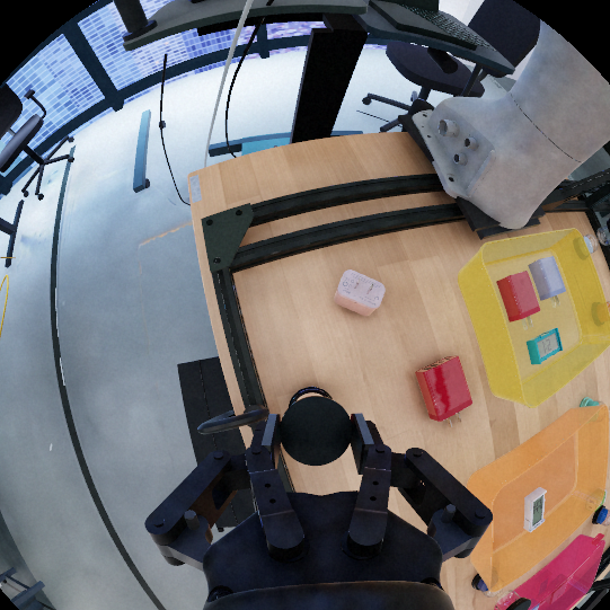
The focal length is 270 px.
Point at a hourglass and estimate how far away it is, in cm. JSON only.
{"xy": [318, 429], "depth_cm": 16.2}
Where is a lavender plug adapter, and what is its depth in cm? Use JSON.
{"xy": [549, 280], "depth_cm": 26.6}
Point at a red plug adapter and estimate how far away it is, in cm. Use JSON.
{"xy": [448, 392], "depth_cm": 24.7}
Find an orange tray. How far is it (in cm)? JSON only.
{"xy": [571, 491], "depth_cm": 25.0}
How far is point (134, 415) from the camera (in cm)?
101.0
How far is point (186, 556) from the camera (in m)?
0.069
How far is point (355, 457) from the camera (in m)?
0.148
